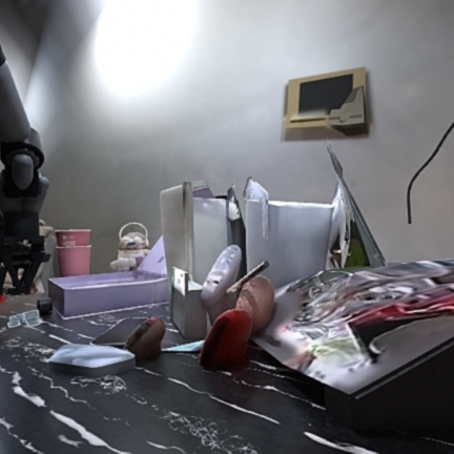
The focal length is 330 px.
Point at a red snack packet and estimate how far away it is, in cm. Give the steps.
Pixel: (226, 327)
Edges: (215, 366), (243, 310)
Size in pixels = √((243 - 215)² + (366 - 310)²) = 63 px
True size ≈ 7.2 cm
Distance from the camera = focal length · true size / size in pixels = 330 · 7.2 / 63 = 37.7 cm
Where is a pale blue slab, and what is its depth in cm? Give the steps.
Pixel: (91, 365)
Edges: (49, 358), (135, 364)
Size in pixels = √((135 - 49)² + (364 - 358)²) = 86 px
True size ≈ 10.1 cm
Distance from the camera = focal length · true size / size in pixels = 330 · 10.1 / 86 = 38.8 cm
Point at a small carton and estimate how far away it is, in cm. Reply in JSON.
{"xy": [189, 297], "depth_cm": 48.5}
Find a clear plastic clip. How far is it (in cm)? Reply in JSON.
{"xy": [26, 316], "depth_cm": 60.3}
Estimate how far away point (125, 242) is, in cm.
96.3
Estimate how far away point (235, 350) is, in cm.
38.9
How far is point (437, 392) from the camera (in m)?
0.249
